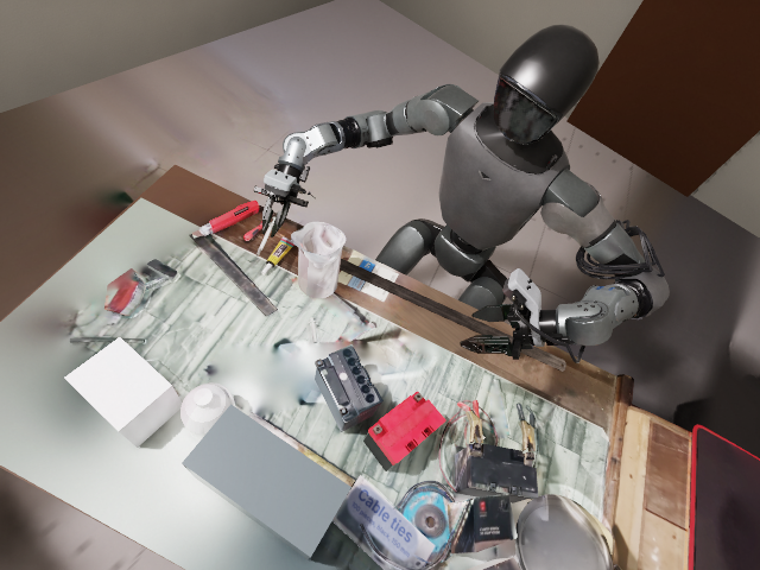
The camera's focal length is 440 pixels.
Q1. What's the depth of the printed plastic packet in this frame in cm? A rough figure will do.
A1. 70 cm.

Q2. how far away is the red-handled clamp at (472,413) from the camera in this shot
In cm, please. A rough figure will do.
A2. 74 cm.

Q3. Compare the large grey box at (296,491) with the dark grey battery at (337,382): which one is closer to the camera?
A3. The large grey box.

Q4. How wide do my fingers need to spread to hold the large grey box at (296,491) in cm? A rough figure will do.
A4. 12 cm.

